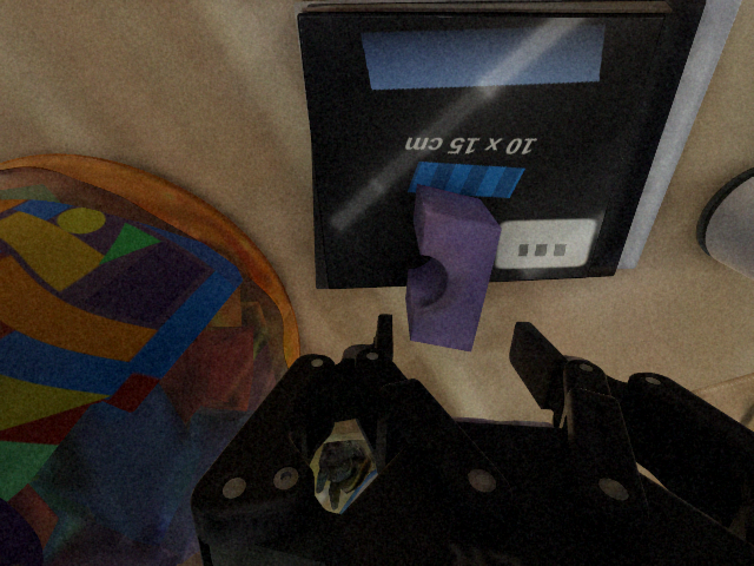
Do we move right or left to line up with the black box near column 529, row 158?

The black box near column 529, row 158? right.

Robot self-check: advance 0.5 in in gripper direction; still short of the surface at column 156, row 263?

yes

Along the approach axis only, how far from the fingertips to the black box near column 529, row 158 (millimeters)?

That'd be 32 mm.

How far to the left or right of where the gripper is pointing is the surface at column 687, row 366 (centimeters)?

Best guess: 23.4 cm to the right.

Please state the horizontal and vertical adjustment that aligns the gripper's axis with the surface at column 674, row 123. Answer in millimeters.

To line the gripper up with the surface at column 674, row 123 in its own frame, it should move 125 mm to the right and 99 mm up.

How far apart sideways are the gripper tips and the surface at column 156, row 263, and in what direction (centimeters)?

Roughly 16.0 cm to the left for the surface at column 156, row 263.

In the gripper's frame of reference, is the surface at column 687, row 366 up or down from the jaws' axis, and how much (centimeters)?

In the gripper's frame, the vertical correction needed to align with the surface at column 687, row 366 is 9.0 cm down.

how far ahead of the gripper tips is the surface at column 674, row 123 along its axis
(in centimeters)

Something like 5.7 cm.

